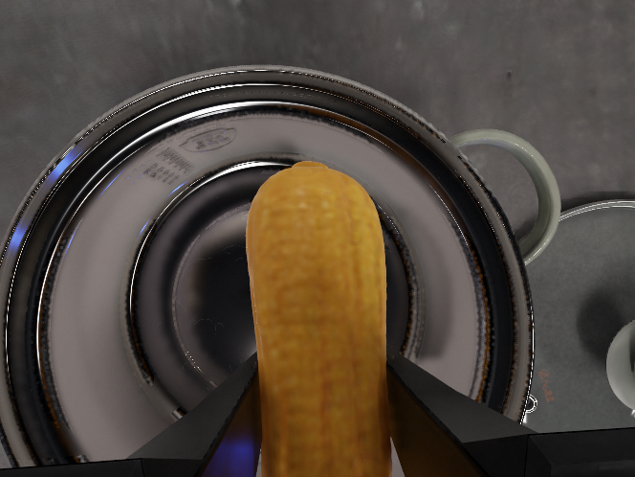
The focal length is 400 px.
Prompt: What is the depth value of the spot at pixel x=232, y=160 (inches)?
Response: The camera is 9.9 inches from the spot at pixel x=232, y=160.

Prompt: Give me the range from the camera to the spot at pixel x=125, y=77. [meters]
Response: The camera is 0.293 meters from the spot at pixel x=125, y=77.

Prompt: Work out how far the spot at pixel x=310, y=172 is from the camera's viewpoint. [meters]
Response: Its depth is about 0.108 meters.

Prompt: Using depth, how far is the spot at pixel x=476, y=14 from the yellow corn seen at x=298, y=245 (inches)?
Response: It's about 11.8 inches.

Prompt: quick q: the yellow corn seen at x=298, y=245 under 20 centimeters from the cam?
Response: Yes

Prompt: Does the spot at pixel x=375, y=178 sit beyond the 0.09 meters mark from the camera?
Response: Yes

